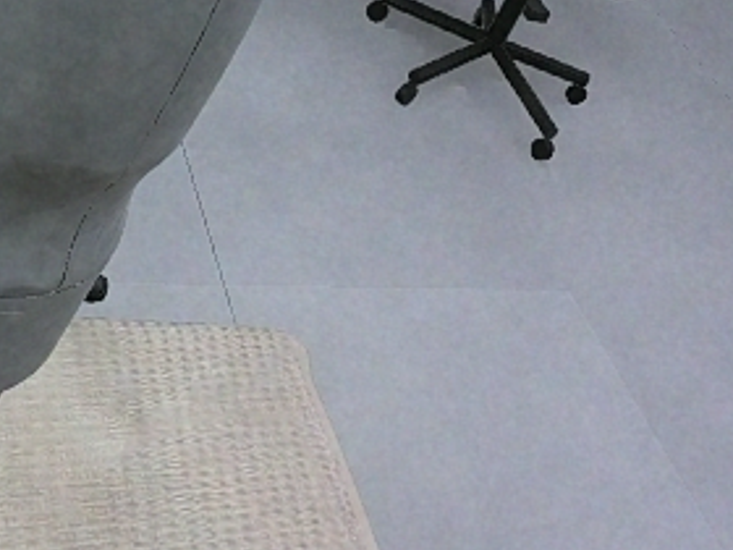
distance camera pixel [320, 480]
(in centimetres) Digits only. 60.9
is pixel [14, 229] behind pixel [179, 328] depth-wise nope
Of the two, pixel [77, 273] and pixel [100, 509], which is closest to the camera? pixel [77, 273]
is the camera less than 100 centimetres away from pixel [74, 352] yep
